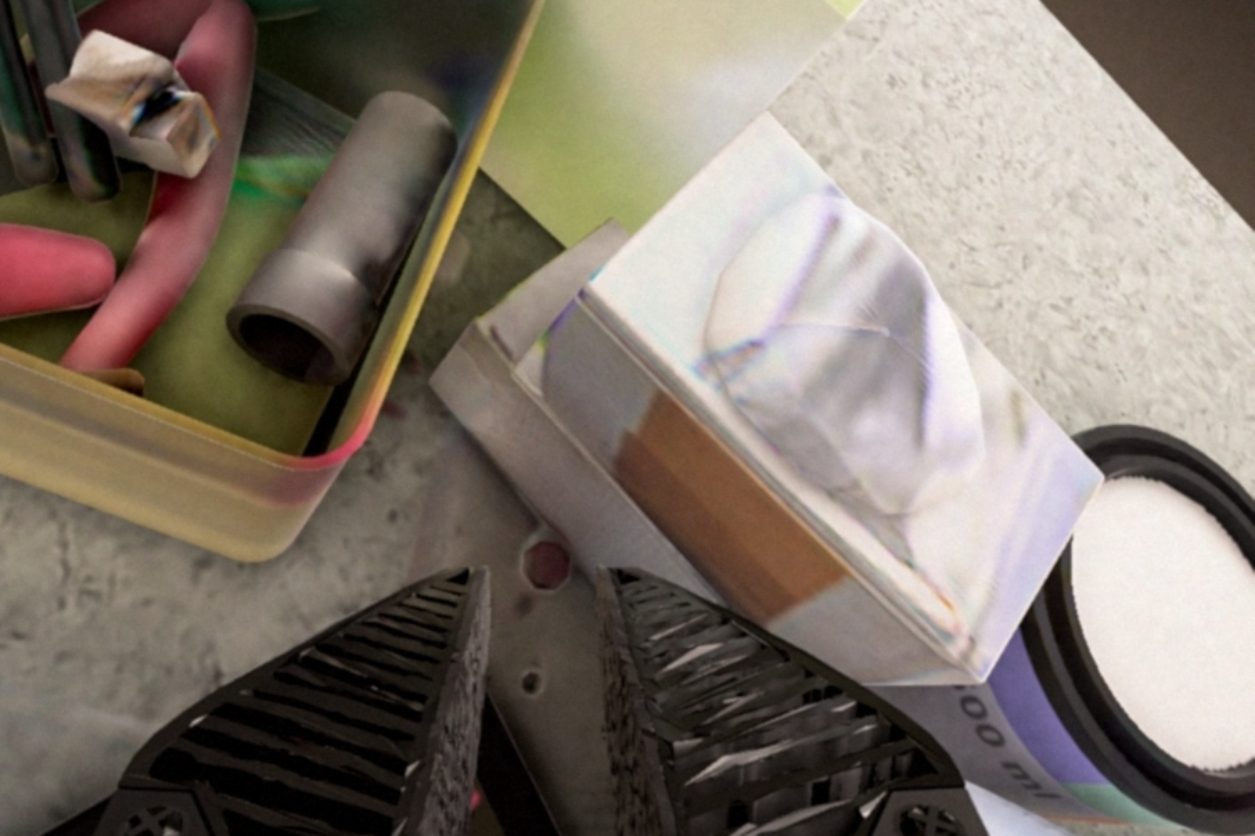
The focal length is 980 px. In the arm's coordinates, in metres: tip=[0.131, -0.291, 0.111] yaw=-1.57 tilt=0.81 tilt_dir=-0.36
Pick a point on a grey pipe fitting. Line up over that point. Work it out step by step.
Grey pipe fitting: at (310, 330)
Spot straight below the gripper: (375, 664)
Gap right in the picture ≈ -0.028 m
Gap up in the picture ≈ 0.059 m
Picture right, in the arm's axes = (cos(yaw), sin(yaw)) = (cos(-1.57), sin(-1.57)) = (0.001, -1.000)
Picture up, in the arm's axes = (-sin(yaw), cos(yaw)) = (1.000, 0.001)
Move = gap right × picture right + gap up × picture up = -0.028 × (0.001, -1.000) + 0.059 × (1.000, 0.001) = (0.059, 0.028) m
Target = tip + move = (0.131, -0.291) + (0.059, 0.028) = (0.190, -0.263) m
Length of the move = √(0.059² + 0.028²) = 0.065 m
Already lined up (within 0.02 m)? 0.065 ≥ 0.02, so no
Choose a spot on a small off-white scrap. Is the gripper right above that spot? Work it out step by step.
Small off-white scrap: at (173, 118)
Spot straight below the gripper: (375, 664)
Gap right in the picture ≈ -0.060 m
Gap up in the picture ≈ 0.096 m
Picture right, in the arm's axes = (cos(yaw), sin(yaw)) = (cos(-1.57), sin(-1.57)) = (0.001, -1.000)
Picture up, in the arm's axes = (-sin(yaw), cos(yaw)) = (1.000, 0.001)
Move = gap right × picture right + gap up × picture up = -0.060 × (0.001, -1.000) + 0.096 × (1.000, 0.001) = (0.096, 0.060) m
Target = tip + move = (0.131, -0.291) + (0.096, 0.060) = (0.227, -0.231) m
Length of the move = √(0.096² + 0.060²) = 0.113 m
Lined up (within 0.02 m)? 0.113 ≥ 0.02, so no
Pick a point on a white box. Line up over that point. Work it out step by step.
White box: at (790, 453)
Spot straight below the gripper: (375, 664)
Gap right in the picture ≈ 0.053 m
Gap up in the picture ≈ 0.030 m
Picture right, in the arm's axes = (cos(yaw), sin(yaw)) = (cos(-1.57), sin(-1.57)) = (0.001, -1.000)
Picture up, in the arm's axes = (-sin(yaw), cos(yaw)) = (1.000, 0.001)
Move = gap right × picture right + gap up × picture up = 0.053 × (0.001, -1.000) + 0.030 × (1.000, 0.001) = (0.030, -0.053) m
Target = tip + move = (0.131, -0.291) + (0.030, -0.053) = (0.161, -0.344) m
Length of the move = √(0.030² + (-0.053)²) = 0.061 m
Already lined up (within 0.02 m)? 0.061 ≥ 0.02, so no
